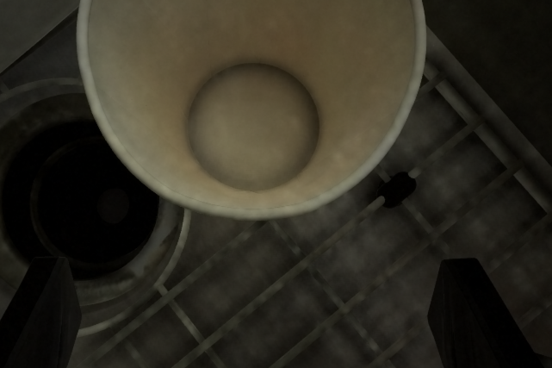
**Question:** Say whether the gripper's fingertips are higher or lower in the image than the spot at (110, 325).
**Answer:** Higher

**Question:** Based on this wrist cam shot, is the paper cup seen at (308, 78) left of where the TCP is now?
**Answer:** No

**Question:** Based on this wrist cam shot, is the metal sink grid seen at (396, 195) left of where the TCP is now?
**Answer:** No

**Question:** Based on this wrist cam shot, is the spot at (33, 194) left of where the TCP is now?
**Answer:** Yes

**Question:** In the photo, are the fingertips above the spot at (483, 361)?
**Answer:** Yes

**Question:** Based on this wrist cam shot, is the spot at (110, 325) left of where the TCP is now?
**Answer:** Yes

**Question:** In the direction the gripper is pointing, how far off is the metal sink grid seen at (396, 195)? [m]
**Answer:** 0.086 metres

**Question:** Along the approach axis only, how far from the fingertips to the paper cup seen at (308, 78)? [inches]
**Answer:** 4.1 inches

